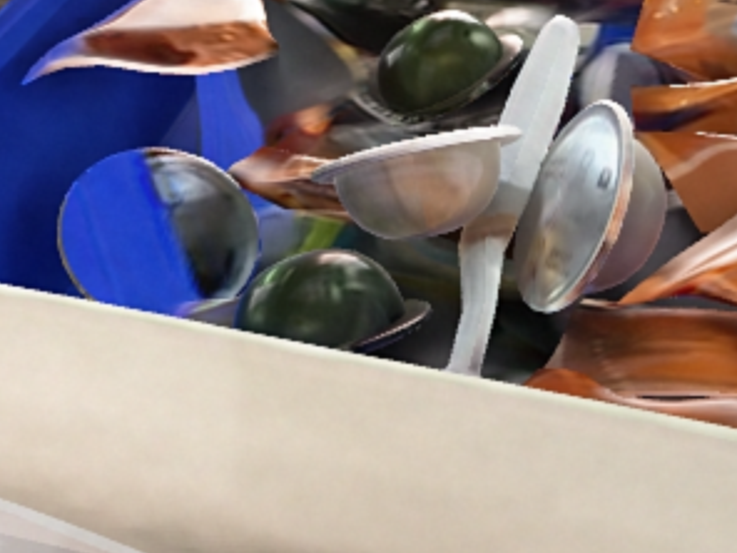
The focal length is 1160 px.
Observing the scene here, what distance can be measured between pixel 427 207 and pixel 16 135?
120 mm

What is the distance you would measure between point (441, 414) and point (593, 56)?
244mm

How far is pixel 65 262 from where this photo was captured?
0.986 feet

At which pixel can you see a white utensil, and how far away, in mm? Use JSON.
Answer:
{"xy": [546, 66], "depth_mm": 351}

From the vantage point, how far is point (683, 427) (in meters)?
0.168

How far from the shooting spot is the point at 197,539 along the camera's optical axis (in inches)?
8.14

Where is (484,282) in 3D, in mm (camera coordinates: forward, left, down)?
(284, -27, 1)

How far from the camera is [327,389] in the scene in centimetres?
17.8

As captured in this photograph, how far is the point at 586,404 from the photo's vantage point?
171 millimetres

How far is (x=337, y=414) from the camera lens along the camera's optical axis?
181mm

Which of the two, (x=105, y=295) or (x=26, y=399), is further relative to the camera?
(x=105, y=295)

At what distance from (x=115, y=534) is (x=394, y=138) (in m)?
0.186

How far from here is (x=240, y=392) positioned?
18.3 centimetres

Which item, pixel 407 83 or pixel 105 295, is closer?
pixel 105 295

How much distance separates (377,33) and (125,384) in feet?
0.800

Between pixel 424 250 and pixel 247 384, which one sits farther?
pixel 424 250

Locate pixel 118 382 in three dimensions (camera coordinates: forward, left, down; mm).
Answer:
(187, 41, 17)

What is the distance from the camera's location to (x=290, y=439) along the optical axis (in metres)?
0.187
